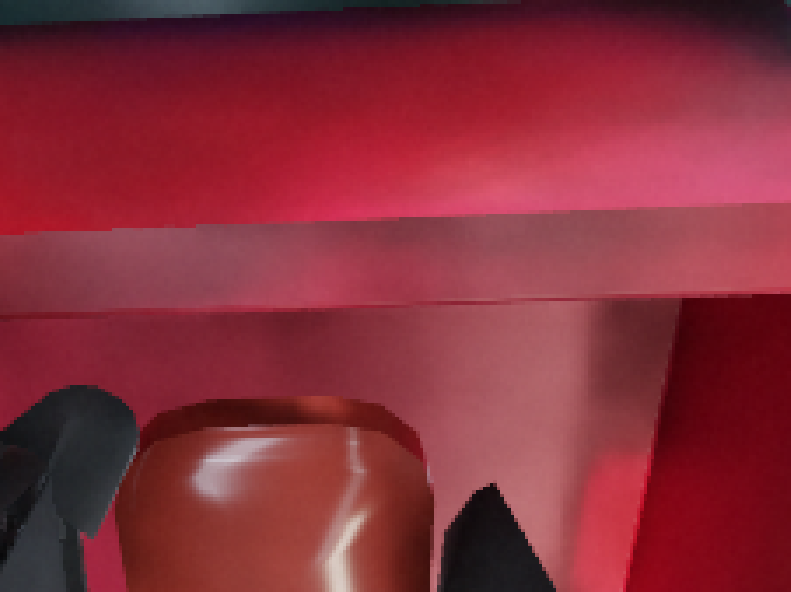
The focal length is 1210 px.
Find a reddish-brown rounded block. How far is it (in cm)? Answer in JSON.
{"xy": [285, 541], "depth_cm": 12.3}
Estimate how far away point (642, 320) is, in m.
0.153
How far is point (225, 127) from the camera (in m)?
0.108
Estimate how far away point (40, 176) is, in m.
0.102
